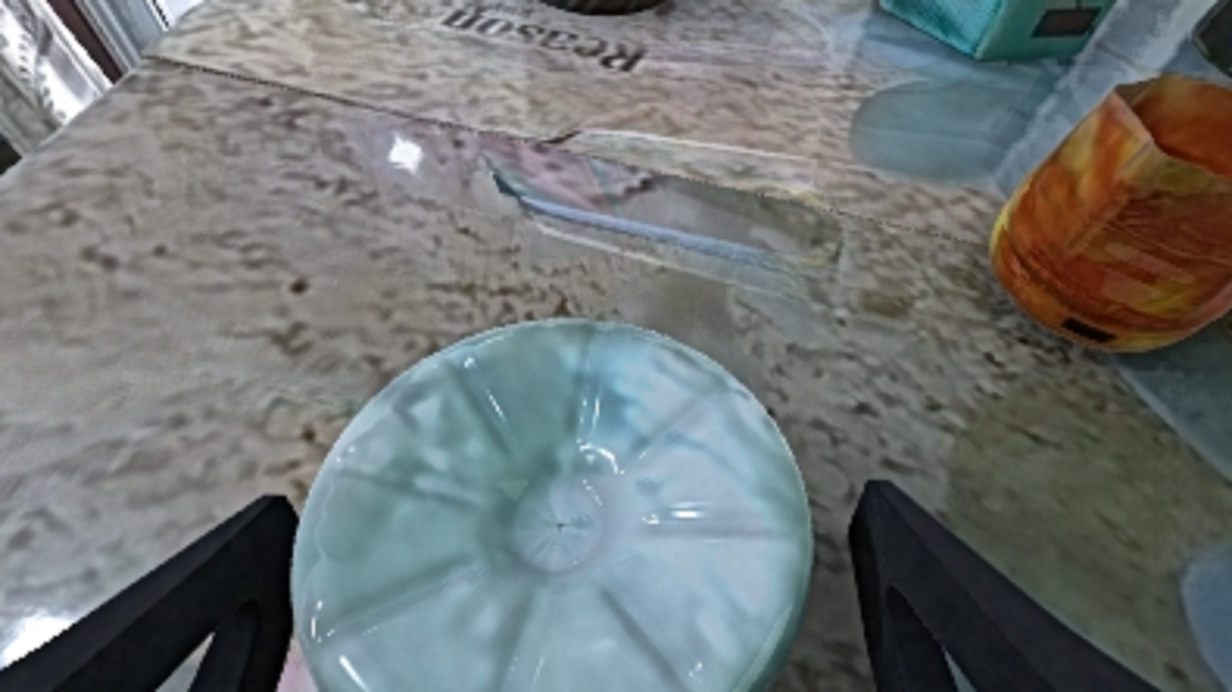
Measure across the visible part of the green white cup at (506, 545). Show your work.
Actual size ~ 6.1 cm
Opposite edges: (327, 456), (776, 680)
Size in the image = sqrt((776 - 327)**2 + (680 - 456)**2) = 502 px
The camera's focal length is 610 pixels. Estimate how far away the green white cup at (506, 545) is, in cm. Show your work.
Depth = focal length * actual size / size in the image = 610 * 6.1 / 502 = 7.4 cm
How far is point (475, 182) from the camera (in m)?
0.22
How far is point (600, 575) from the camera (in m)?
0.07
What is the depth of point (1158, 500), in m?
0.17
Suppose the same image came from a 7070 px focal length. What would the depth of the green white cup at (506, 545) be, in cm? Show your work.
Depth = focal length * actual size / size in the image = 7070 * 6.1 / 502 = 85.9 cm
